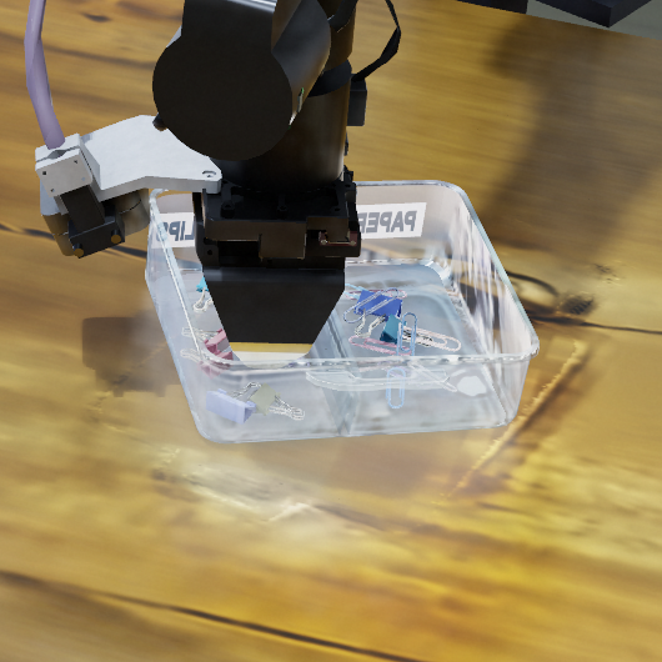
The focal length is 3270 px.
distance camera to the spot at pixel [301, 69] (feet) = 4.2
the spot at pixel [475, 503] z distance from camera (feet) = 4.5
range the spot at pixel [475, 503] to the spot at pixel [195, 636] (feet) = 0.5
distance camera to the spot at pixel [210, 595] (feet) = 4.2
distance from camera to the spot at pixel [135, 125] (feet) = 4.6
Euclidean distance the spot at pixel [158, 548] to the spot at pixel [301, 69] (feet) = 0.7
